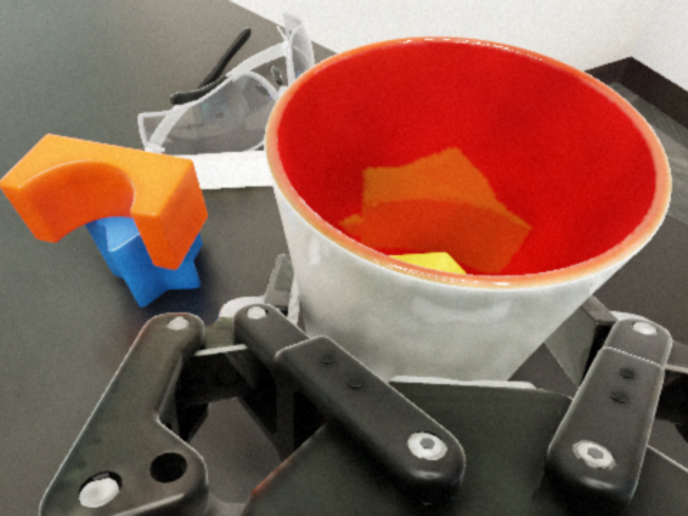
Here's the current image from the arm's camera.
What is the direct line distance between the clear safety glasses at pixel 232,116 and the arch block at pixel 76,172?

It comes to 4.2 inches.

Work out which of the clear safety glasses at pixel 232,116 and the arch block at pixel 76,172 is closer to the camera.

It's the arch block.

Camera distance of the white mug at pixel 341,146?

That's 6.0 inches.

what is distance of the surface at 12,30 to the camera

Somewhere near 14.3 inches.

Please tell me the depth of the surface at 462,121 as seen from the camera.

Maybe 6.1 inches.

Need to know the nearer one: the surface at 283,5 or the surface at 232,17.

Closer: the surface at 232,17

